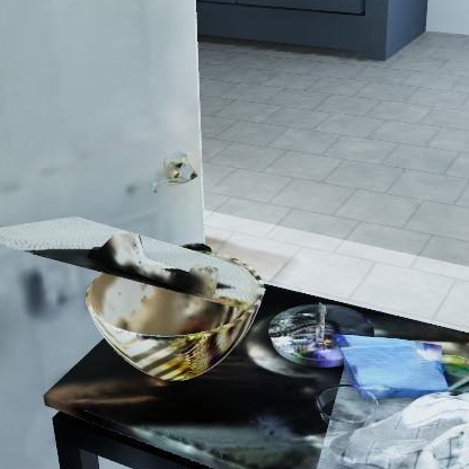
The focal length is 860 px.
the small clear container located at (x=357, y=403) width, estimated:
0.3 ft.
the flat grey slab camera distance:
4.7 ft.
